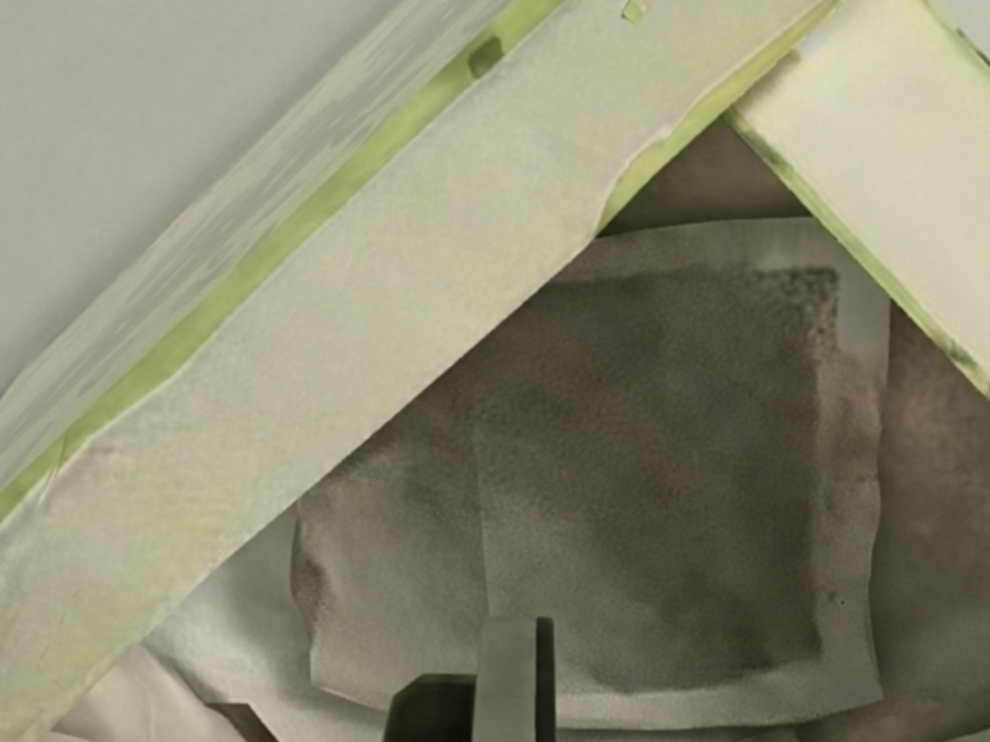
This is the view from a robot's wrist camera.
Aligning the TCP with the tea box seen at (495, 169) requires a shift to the left.
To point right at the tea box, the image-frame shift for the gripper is up.
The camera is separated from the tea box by 15.7 cm.
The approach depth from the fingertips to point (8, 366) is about 13.0 cm.
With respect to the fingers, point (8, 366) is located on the left.
